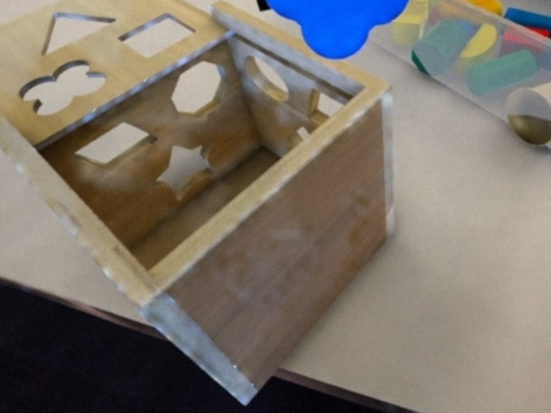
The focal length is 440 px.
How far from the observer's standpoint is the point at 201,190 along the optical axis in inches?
14.04

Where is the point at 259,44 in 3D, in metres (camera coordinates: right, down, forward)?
(-0.009, -0.098, 0.257)

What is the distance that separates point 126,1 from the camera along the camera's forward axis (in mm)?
315

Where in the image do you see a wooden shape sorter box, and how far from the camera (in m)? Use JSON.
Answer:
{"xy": [251, 241], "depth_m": 0.192}

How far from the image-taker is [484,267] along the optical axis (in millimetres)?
288

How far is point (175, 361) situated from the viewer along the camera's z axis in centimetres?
111.4

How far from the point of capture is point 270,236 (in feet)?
0.656

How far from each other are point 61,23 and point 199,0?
16.2 cm

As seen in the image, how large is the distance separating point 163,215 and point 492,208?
0.240m

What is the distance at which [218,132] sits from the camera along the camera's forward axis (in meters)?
0.331

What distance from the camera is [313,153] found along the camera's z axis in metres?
0.188

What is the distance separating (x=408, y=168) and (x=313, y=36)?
240 millimetres

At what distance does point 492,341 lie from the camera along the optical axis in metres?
0.264

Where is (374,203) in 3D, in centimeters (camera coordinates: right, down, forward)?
(6.1, -0.3, 26.3)
